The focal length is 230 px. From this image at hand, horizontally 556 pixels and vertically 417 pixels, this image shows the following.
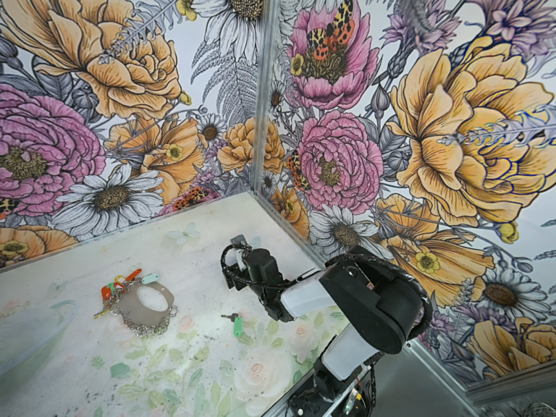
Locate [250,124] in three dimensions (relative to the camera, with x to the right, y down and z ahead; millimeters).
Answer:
(-112, -335, 932)

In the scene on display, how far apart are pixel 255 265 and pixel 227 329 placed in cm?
25.7

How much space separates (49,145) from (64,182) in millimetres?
116

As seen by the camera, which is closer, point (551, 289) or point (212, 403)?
point (551, 289)

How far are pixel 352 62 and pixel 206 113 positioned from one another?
1.586 feet

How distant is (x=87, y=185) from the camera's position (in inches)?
27.93

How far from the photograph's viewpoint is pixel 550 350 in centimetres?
45.3

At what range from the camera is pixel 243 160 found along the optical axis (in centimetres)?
102.5

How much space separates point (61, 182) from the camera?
2.176ft

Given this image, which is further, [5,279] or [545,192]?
[5,279]

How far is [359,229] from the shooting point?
73.7 cm

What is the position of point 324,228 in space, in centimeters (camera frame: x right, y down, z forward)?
(17.4, 7.4, 86.7)

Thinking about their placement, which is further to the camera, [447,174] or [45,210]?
[45,210]

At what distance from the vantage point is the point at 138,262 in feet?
2.46

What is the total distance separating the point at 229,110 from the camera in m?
0.84

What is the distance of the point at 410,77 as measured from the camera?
491mm

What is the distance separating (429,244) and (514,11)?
1.473ft
